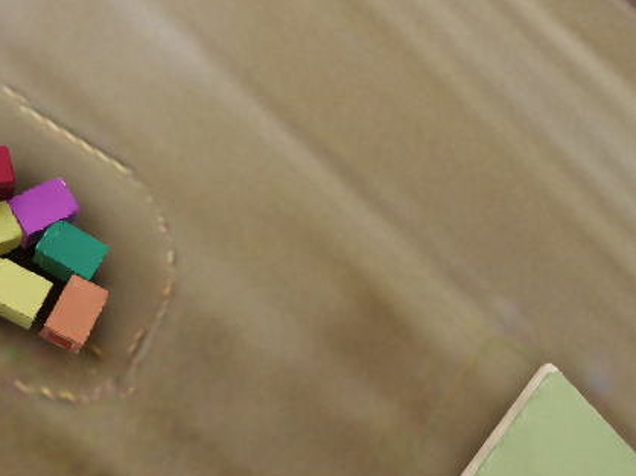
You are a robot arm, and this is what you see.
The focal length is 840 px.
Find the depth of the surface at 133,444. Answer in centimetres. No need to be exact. 15 centimetres.
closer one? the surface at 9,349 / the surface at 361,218 The surface at 9,349.
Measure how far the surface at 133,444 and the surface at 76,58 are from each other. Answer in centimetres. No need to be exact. 8 centimetres.
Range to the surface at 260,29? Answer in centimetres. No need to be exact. 20 centimetres.
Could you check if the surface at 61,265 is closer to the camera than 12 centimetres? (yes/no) No.
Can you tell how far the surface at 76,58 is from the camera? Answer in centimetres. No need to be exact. 17 centimetres.
